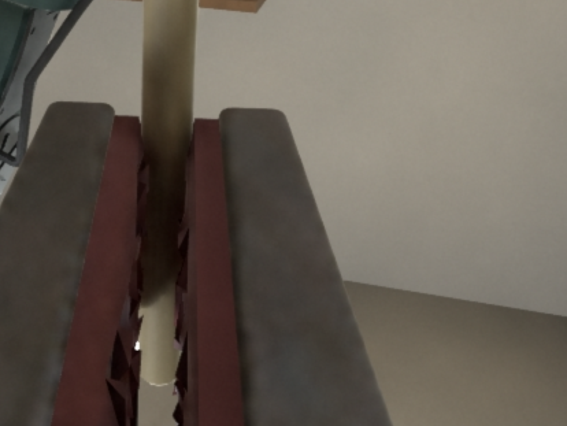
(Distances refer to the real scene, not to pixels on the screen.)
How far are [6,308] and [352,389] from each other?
18 mm

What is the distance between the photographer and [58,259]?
0.048m

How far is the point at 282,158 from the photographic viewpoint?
0.207 feet

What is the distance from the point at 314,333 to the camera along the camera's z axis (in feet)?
0.146

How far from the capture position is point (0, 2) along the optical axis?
0.353 m

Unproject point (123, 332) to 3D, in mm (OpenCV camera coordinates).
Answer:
(-9, 7, 48)

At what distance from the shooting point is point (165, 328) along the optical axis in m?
0.075

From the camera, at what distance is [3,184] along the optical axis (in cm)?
43.6

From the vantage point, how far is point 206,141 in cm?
6.6

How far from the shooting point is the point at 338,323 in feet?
0.149

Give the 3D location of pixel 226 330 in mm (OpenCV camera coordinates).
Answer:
(-3, 6, 45)

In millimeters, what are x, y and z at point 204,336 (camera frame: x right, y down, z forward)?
(-4, 6, 44)

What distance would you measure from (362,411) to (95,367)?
0.013 meters

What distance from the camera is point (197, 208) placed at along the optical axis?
5.6 centimetres
